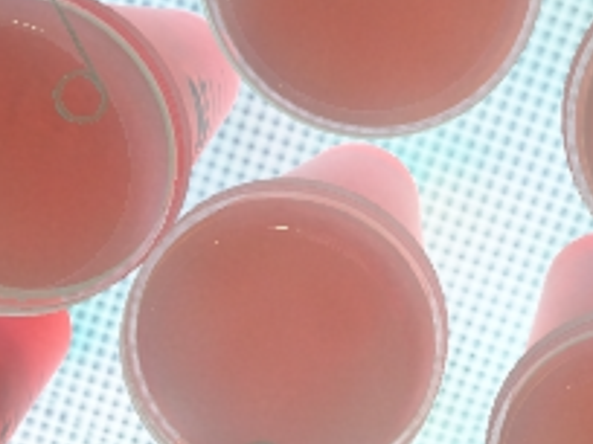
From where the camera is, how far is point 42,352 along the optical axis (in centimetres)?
52.1

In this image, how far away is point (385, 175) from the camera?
46.1cm

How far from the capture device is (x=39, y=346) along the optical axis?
0.52m

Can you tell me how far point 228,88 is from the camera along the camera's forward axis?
49.0 cm

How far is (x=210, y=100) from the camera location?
442 millimetres

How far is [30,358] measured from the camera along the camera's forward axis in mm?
506
